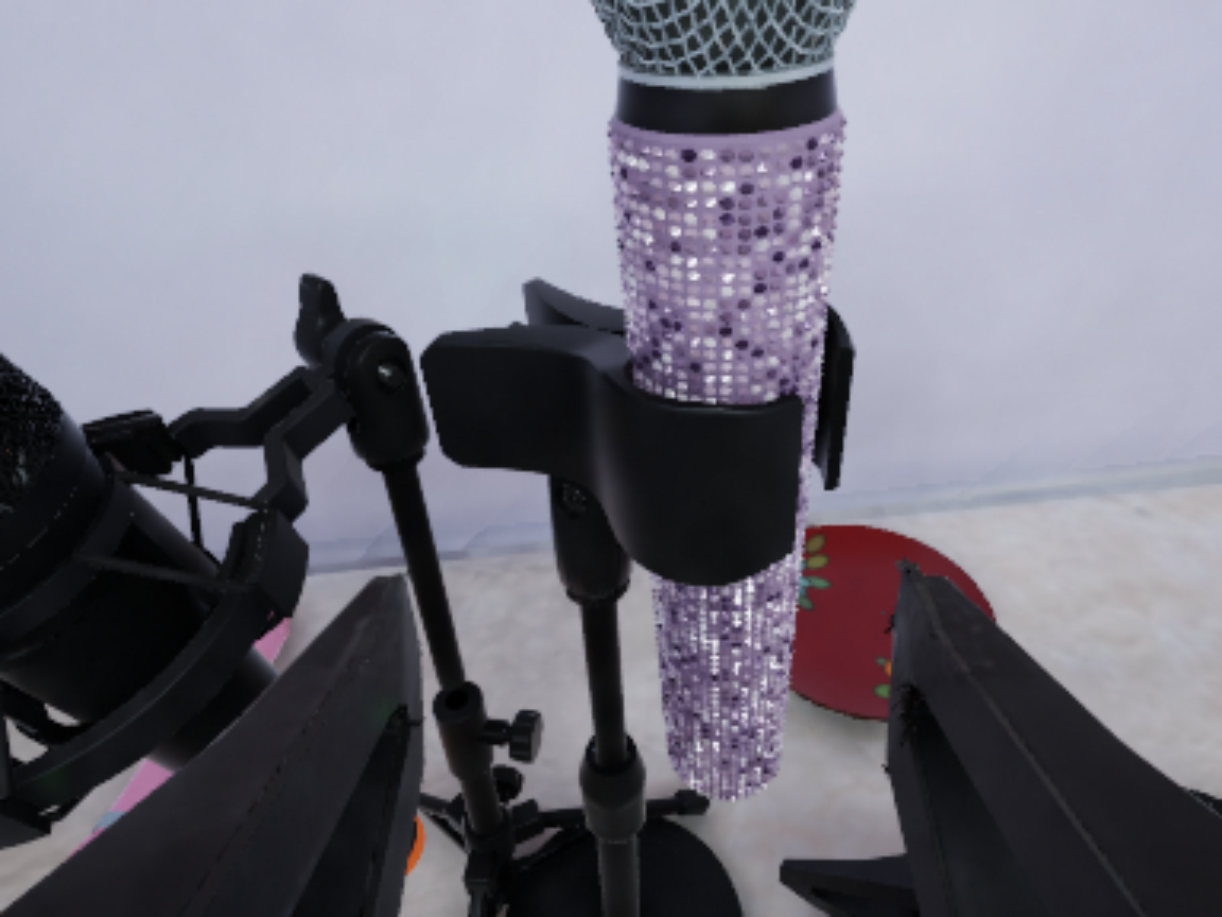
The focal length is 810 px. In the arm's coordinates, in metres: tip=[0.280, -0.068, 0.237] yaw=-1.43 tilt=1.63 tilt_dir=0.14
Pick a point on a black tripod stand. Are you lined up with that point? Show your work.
Black tripod stand: pixel (348, 364)
Spot straight below the gripper: below the image
Gap right in the image ≈ -0.075 m
Gap up in the image ≈ 0.098 m
Image right, in the arm's axes = (cos(yaw), sin(yaw)) = (cos(-1.43), sin(-1.43)) = (0.140, -0.990)
Image up, in the arm's axes = (-sin(yaw), cos(yaw)) = (0.990, 0.140)
Move = gap right × image right + gap up × image up = -0.075 × (0.140, -0.990) + 0.098 × (0.990, 0.140) = (0.087, 0.088) m
Target = tip + move = (0.280, -0.068) + (0.087, 0.088) = (0.367, 0.020) m
Length of the move = √(0.087² + 0.088²) = 0.124 m
Lined up (within 0.02 m)? 0.124 ≥ 0.02, so no
